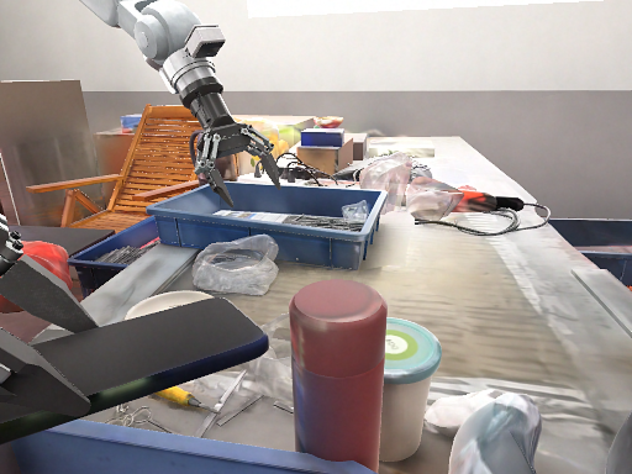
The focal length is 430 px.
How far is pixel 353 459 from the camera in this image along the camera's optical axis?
0.955 feet

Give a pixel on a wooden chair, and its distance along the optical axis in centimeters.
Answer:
(105,224), 199.6 centimeters

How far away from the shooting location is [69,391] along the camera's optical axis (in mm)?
176

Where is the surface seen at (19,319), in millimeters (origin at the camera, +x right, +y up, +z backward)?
(-1255, -347, -1823)

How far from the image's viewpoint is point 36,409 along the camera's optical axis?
18.0 centimetres

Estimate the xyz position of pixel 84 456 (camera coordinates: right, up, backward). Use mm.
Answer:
(-171, -162, -319)

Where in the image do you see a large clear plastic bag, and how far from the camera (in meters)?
(232, 273), 0.681 meters

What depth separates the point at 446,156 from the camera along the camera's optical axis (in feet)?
5.669

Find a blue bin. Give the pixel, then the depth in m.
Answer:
[343, 248], 0.737 m

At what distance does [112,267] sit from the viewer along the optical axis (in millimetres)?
1013

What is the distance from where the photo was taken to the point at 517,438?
0.311 meters

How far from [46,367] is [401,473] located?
31.0cm

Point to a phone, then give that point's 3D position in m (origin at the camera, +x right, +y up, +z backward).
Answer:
(166, 361), at (-0.072, -0.059, -0.206)

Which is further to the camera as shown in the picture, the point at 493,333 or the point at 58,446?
the point at 493,333

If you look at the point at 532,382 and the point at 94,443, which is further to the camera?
the point at 532,382

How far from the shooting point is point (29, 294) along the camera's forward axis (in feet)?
0.768

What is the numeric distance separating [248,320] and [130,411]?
28.9cm

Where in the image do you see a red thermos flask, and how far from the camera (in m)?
(356, 417), 0.278 m

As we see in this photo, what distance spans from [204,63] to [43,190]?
1571 mm

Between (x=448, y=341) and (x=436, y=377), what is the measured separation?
76mm

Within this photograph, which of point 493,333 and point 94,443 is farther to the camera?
point 493,333

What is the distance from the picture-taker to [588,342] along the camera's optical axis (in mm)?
535
